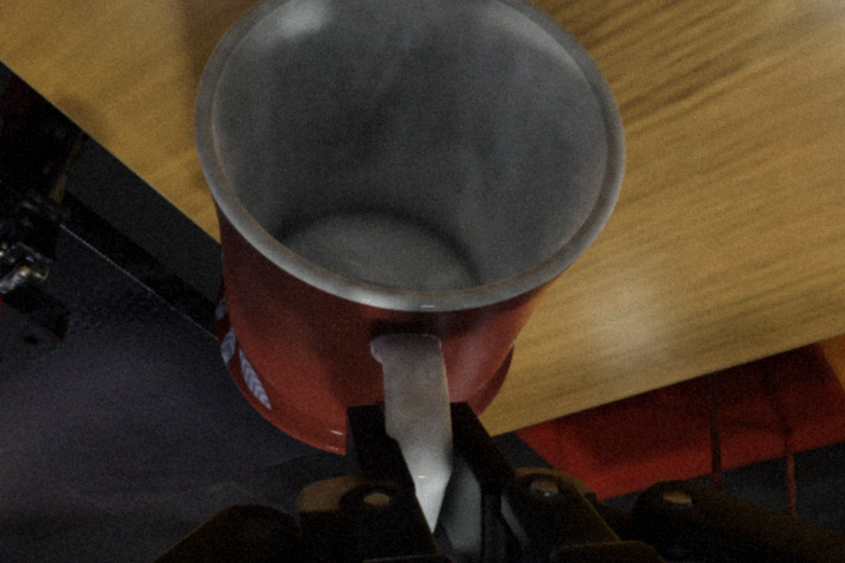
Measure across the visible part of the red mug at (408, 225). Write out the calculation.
True size ~ 8.0 cm
Edge pixels: (194, 105), (540, 299)
Apparent size = sqrt((540 - 194)**2 + (299 - 105)**2) = 397 px
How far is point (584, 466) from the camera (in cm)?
196.4
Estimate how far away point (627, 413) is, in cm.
177.6
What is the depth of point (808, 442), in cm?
181.1
